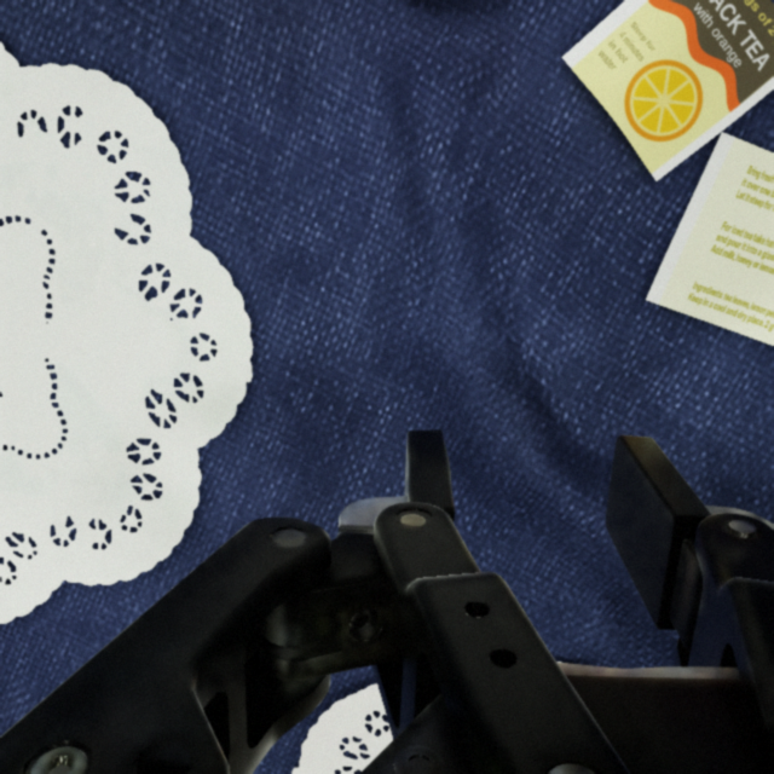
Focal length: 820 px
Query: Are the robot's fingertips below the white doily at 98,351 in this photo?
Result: Yes
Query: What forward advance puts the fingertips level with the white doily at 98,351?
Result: 16.2 centimeters
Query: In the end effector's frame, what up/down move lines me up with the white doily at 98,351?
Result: Down by 2.2 centimeters
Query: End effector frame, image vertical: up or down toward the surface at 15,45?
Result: Up
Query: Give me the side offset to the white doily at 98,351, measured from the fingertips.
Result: Left by 14.7 centimeters
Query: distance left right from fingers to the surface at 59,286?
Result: Left by 16.0 centimeters
